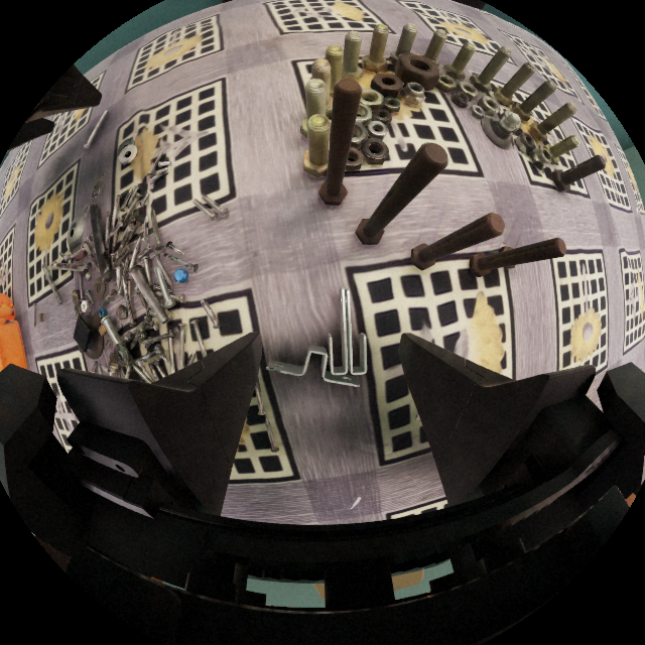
1. the depth at the dark brown bolt at pixel column 333, row 186?
114 millimetres.
2. Tell me the distance from the viewpoint to the small silver bracket at pixel column 350, row 382.
124 millimetres.
3. Need depth of the point at column 388, row 410 from the camera.
143 millimetres.
